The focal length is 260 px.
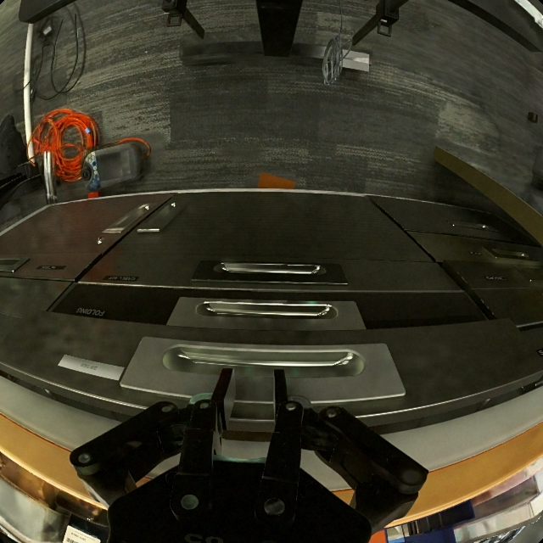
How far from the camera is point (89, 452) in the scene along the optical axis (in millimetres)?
66

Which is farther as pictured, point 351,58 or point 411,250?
point 351,58

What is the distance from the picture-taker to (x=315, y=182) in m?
0.908

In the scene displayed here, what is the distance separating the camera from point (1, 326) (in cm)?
20.8

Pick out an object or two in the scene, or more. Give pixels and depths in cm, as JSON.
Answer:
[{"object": "drawer", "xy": [156, 265], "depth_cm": 35.9}, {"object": "cabinet panel", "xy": [236, 213], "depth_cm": 56.6}]

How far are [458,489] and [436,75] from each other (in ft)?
3.797

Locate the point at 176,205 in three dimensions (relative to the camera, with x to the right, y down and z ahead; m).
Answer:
(-0.233, -0.160, 0.598)

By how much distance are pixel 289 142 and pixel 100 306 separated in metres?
0.793

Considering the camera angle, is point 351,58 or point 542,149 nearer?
point 351,58

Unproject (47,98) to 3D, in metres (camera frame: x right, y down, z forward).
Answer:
(-0.966, -0.746, 0.658)

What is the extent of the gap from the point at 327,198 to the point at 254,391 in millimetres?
626

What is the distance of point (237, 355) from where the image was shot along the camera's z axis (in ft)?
0.639

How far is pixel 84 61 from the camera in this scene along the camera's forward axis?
610 millimetres

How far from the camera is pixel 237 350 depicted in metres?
0.193

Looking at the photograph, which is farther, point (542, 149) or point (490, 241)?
point (542, 149)

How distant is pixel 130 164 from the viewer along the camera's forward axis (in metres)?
0.793

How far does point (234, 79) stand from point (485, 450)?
1031 millimetres

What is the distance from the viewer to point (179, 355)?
0.637ft
